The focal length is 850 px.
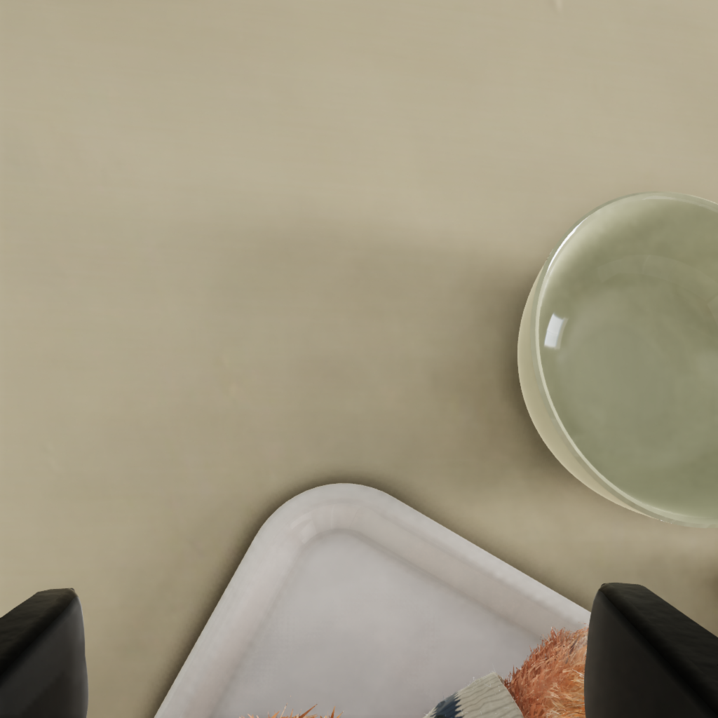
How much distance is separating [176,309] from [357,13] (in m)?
0.15

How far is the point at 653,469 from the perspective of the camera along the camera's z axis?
331 mm

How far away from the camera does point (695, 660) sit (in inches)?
3.69

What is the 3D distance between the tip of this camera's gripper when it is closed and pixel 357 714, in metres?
0.19

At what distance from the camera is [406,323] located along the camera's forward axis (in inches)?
13.18

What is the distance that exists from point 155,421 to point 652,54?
0.930 feet

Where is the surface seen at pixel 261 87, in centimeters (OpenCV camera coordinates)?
(-4.0, -11.0, 34.3)

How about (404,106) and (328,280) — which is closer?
(328,280)

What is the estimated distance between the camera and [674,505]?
12.11 inches

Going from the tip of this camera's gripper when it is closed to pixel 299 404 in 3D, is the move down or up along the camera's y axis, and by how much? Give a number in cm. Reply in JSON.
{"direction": "up", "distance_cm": 2.4}

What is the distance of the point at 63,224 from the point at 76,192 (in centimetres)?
1.3

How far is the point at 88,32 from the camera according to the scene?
33.0 centimetres

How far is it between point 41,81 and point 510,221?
19.4 cm

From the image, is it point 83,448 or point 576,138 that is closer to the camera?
point 83,448

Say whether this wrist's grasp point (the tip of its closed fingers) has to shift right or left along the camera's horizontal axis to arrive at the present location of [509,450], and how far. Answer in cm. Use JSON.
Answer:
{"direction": "right", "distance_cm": 6.2}

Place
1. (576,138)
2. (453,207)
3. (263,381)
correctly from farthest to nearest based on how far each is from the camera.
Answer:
(576,138), (453,207), (263,381)

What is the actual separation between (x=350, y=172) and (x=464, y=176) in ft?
0.16

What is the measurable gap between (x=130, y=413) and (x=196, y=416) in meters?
0.02

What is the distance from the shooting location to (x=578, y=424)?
1.088 feet

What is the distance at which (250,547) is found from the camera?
0.948ft

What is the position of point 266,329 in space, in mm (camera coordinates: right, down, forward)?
(-35, -11, 320)

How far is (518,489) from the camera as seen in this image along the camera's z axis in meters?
0.33

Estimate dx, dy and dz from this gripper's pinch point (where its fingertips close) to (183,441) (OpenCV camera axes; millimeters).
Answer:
(-60, -12, 181)

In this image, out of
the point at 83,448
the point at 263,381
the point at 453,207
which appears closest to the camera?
the point at 83,448

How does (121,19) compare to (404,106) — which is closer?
(121,19)

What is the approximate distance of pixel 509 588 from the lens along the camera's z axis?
30.9cm

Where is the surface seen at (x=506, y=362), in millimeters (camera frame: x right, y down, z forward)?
(60, 2, 342)
